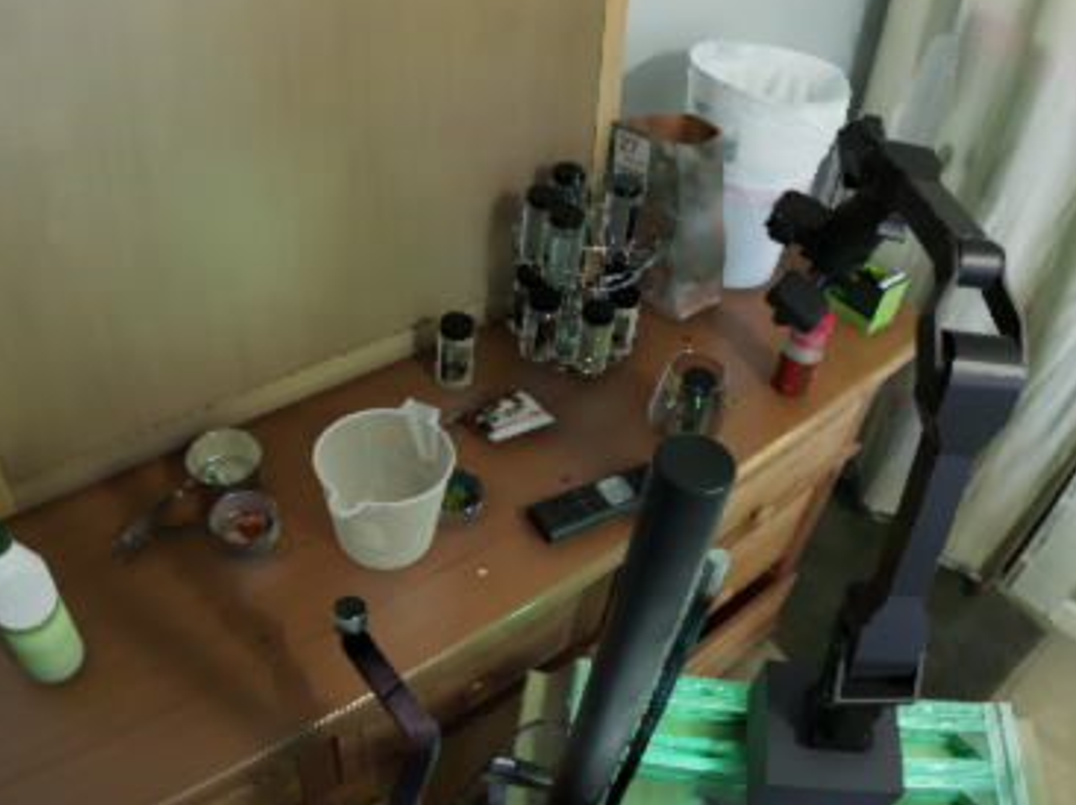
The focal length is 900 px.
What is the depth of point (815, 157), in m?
1.182
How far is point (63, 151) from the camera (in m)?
0.753
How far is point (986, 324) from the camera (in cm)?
167.2
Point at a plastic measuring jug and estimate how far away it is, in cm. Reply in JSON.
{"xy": [407, 477], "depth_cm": 93.9}
